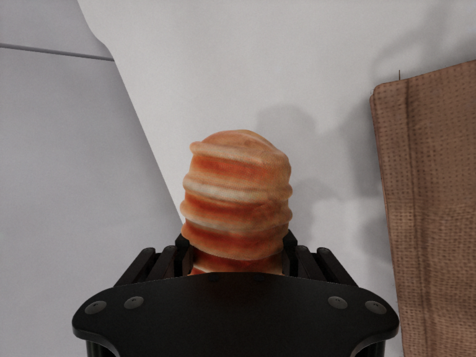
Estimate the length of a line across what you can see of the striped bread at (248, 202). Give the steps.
Actual size ≈ 5.7 cm
Endpoints: (180, 202), (288, 202)
Apparent size = 288 − 180 = 108 px
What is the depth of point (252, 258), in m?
0.108
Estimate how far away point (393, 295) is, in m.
0.175
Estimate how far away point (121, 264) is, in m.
0.264
